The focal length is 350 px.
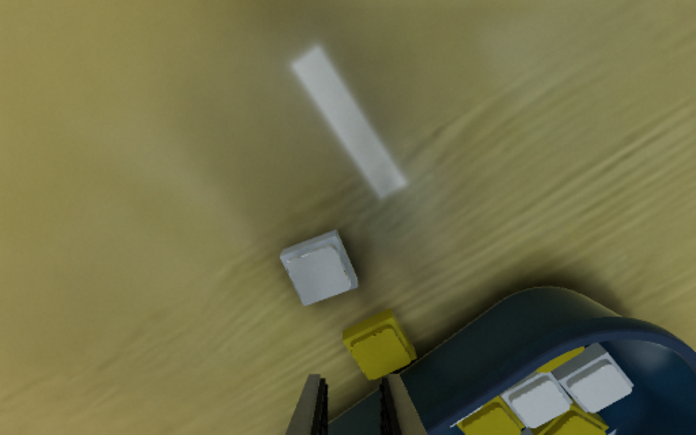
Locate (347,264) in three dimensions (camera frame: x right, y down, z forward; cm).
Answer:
(0.0, 2.4, 18.2)

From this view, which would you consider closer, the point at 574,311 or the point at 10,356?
the point at 574,311

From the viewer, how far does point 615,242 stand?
19.1 centimetres

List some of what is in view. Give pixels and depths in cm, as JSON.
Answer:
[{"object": "yellow square brick", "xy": [385, 339], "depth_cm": 19.1}, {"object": "white brick", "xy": [307, 264], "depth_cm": 17.7}]

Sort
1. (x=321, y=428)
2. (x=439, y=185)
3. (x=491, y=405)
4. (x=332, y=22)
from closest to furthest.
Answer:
(x=321, y=428) < (x=332, y=22) < (x=439, y=185) < (x=491, y=405)

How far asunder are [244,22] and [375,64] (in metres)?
0.06

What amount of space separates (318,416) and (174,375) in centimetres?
15.0

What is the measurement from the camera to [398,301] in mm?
201

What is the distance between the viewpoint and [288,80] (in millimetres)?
164

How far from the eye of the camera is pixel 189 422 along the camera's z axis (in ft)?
0.74

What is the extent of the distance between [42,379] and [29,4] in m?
0.21

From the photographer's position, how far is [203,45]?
0.523 feet

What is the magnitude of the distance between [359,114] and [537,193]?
100 millimetres

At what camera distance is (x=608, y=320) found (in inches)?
5.68

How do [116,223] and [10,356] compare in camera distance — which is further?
[10,356]

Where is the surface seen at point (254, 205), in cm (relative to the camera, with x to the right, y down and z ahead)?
(-4.8, -0.6, 18.3)

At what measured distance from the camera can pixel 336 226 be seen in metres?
0.19

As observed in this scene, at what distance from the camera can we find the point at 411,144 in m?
0.17
